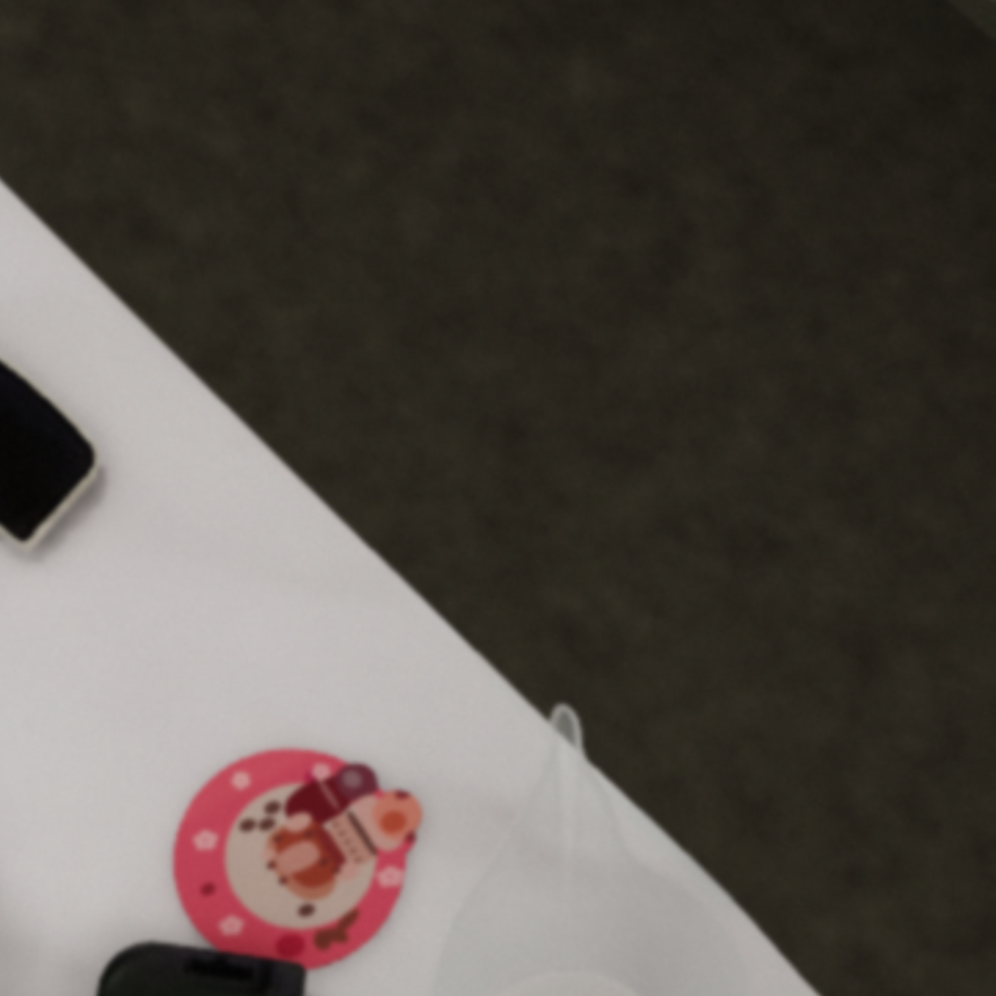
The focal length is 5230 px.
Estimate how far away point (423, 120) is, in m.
3.437
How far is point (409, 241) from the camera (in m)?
3.418
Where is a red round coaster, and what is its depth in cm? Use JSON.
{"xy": [302, 884], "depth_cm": 258.3}
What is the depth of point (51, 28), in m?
3.459
